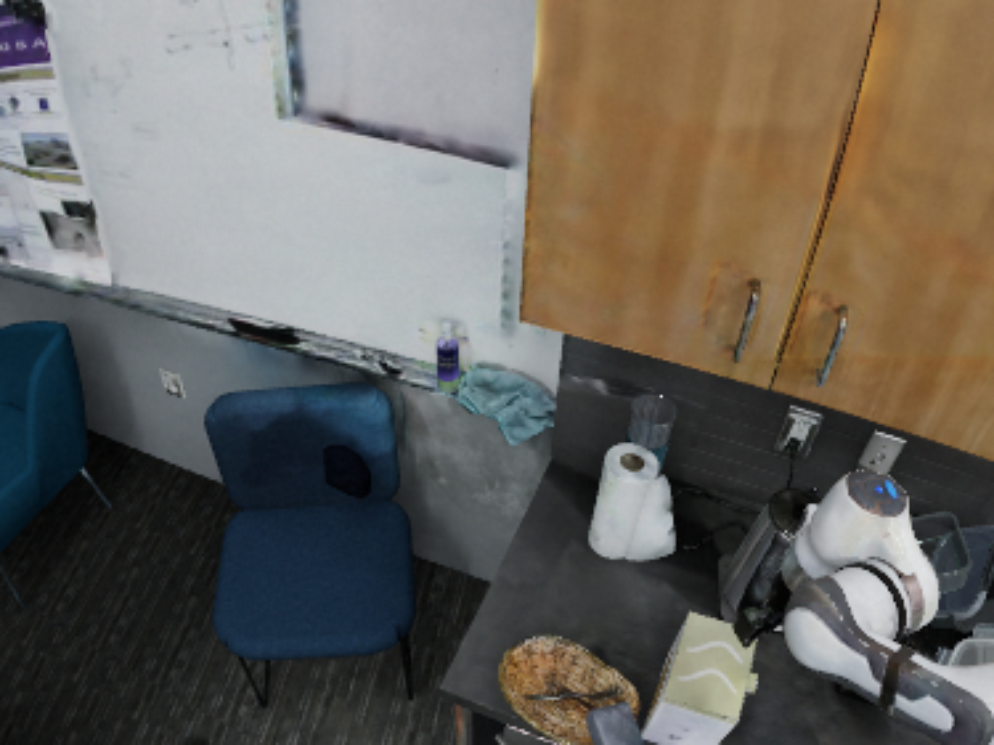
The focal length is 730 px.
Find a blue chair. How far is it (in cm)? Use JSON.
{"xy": [303, 494], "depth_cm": 188.5}
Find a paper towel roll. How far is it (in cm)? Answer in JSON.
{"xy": [632, 531], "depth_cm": 126.6}
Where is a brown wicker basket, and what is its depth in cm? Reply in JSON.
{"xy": [589, 669], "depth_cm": 112.4}
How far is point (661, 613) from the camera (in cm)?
123.4
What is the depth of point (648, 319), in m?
0.89
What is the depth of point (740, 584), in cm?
118.1
